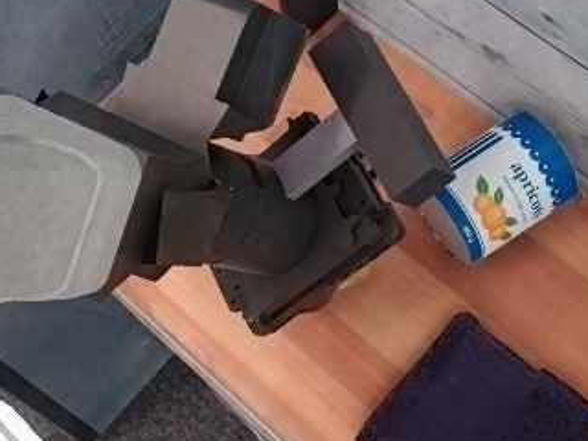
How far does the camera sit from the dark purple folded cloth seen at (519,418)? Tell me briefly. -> 59.1 cm.
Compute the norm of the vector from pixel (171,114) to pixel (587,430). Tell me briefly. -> That's roughly 31.0 cm.
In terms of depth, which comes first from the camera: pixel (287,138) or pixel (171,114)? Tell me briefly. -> Looks like pixel (171,114).
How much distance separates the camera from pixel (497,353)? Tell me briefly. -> 60.7 cm from the camera.
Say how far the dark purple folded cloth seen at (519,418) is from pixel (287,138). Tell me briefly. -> Roughly 20.8 cm.
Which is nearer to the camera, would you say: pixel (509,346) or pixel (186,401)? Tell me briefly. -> Should be pixel (509,346).
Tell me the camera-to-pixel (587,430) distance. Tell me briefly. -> Roughly 58.5 cm.
